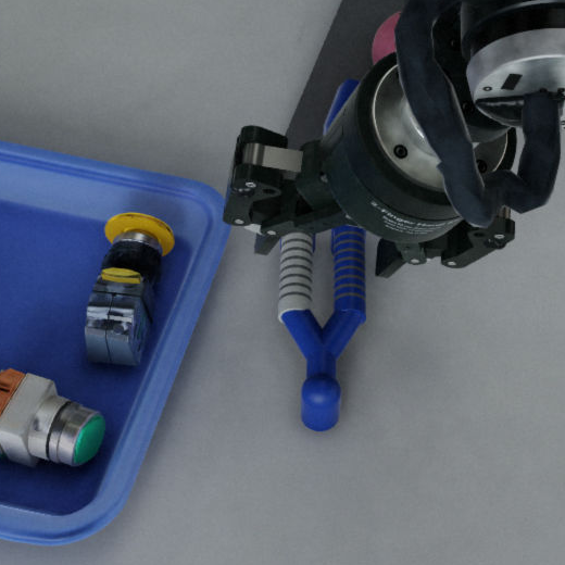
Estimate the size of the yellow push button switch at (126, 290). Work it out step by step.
Real size ≈ 8.2 cm
Edges: (111, 362), (144, 214)
Size in pixels = √((144 - 111)² + (362 - 214)²) = 152 px
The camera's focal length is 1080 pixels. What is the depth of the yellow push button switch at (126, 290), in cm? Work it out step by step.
Distance = focal length · real size / size in pixels = 1080 · 8.2 / 152 = 58.3 cm
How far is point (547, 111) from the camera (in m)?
0.35
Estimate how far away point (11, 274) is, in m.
0.61
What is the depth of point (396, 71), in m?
0.45
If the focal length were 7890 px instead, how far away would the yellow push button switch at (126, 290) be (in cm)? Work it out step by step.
Distance = focal length · real size / size in pixels = 7890 · 8.2 / 152 = 425.6 cm
